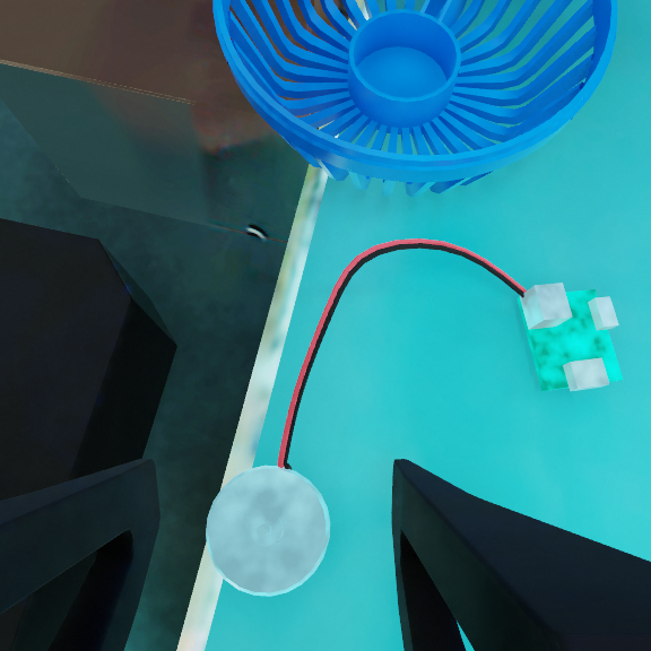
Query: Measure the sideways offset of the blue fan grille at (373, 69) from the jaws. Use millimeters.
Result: right 22 mm
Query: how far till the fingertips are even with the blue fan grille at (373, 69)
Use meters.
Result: 0.070 m
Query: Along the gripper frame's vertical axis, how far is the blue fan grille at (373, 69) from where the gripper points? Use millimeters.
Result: up 83 mm
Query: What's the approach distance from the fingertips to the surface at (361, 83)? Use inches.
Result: 2.1 in
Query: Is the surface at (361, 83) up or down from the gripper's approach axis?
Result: up
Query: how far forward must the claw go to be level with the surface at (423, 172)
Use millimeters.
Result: 19 mm
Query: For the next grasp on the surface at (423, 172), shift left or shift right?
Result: right
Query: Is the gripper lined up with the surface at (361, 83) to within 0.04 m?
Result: no
